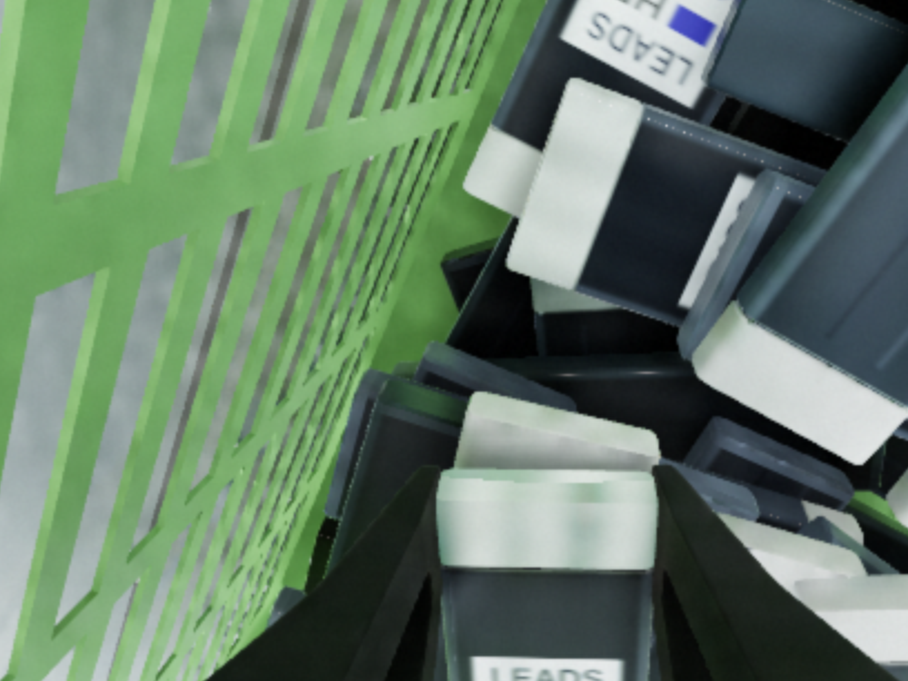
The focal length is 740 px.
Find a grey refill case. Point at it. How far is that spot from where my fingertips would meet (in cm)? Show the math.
Where the fingertips would meet: at (546, 496), depth ≈ 11.1 cm
Grey refill case: at (782, 192), depth ≈ 10.6 cm
Forward = object depth − fingertip depth = 10.6 − 11.1 = -0.5 cm
Right of the fingertips ≈ 3.4 cm
Down from the fingertips ≈ -4.5 cm
Total distance = √(forward² + right² + down²) = √((-0.5)² + 3.4² + (-4.5)²) = 5.7 cm
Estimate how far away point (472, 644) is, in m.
0.113
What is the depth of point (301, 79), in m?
0.069
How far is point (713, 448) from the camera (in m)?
0.143
